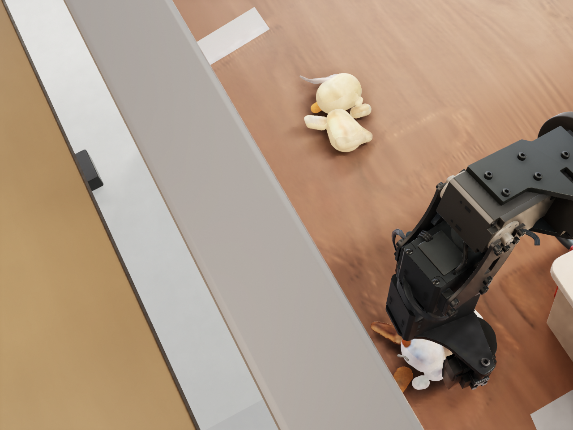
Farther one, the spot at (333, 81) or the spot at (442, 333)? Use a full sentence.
Of the spot at (333, 81) and the spot at (442, 333), the one sitting further away is the spot at (333, 81).
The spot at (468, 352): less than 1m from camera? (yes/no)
yes
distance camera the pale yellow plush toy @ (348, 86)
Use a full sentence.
The camera sees the pale yellow plush toy @ (348, 86) at a depth of 0.708m.
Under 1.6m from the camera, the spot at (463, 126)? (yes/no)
yes
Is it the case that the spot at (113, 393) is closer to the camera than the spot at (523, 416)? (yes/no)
no
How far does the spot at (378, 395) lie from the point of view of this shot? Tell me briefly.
The spot at (378, 395) sits 0.357m from the camera.
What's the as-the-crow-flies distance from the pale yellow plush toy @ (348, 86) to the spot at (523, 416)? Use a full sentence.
The distance from the pale yellow plush toy @ (348, 86) to the spot at (523, 416) is 0.283m.
